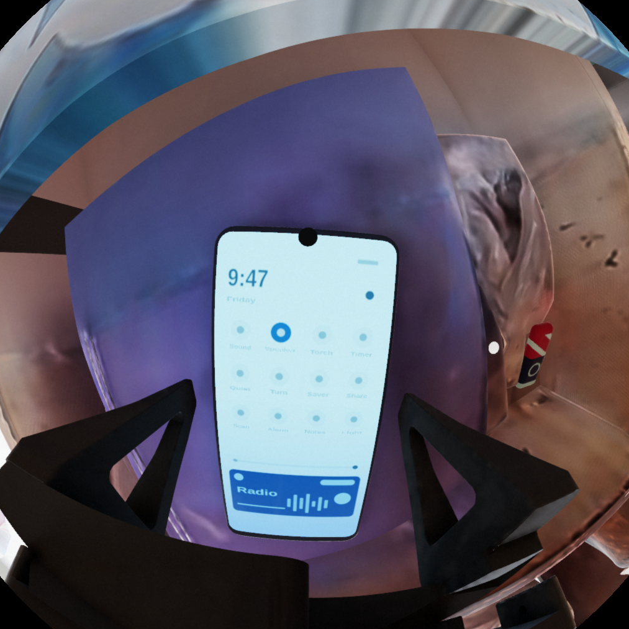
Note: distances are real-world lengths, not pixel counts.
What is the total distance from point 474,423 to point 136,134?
317mm

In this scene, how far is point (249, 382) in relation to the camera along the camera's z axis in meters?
0.11

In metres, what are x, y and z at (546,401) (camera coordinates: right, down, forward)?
(0.200, 0.075, 0.177)

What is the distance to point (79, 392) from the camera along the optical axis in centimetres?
12.2

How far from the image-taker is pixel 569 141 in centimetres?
9.3

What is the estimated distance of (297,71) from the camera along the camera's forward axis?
0.16m

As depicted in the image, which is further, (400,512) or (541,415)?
(541,415)

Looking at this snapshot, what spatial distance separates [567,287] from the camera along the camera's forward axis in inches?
5.57

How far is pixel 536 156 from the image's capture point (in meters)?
0.12

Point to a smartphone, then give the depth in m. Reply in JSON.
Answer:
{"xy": [331, 350], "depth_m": 0.106}

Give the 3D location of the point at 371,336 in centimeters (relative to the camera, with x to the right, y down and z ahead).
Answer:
(2.2, 0.9, 10.6)

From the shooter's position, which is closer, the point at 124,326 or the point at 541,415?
the point at 124,326

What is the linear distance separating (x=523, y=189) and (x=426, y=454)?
6.02 inches

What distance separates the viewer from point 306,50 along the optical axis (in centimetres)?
15.8

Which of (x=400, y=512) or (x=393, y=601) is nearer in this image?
(x=393, y=601)

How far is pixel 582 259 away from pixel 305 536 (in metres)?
0.23

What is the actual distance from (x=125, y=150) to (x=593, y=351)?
38.1 centimetres

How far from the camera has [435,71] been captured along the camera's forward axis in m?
0.16
